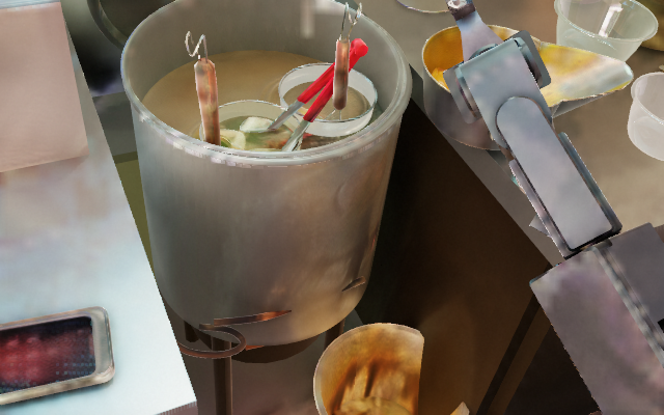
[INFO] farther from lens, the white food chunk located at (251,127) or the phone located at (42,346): white food chunk
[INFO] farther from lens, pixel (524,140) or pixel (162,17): pixel (162,17)
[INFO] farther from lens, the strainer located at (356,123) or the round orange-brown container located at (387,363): round orange-brown container
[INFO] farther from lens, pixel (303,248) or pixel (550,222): pixel (303,248)
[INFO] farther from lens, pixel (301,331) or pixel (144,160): pixel (301,331)
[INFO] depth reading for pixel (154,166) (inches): 39.7
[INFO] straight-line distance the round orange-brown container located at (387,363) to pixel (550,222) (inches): 33.7
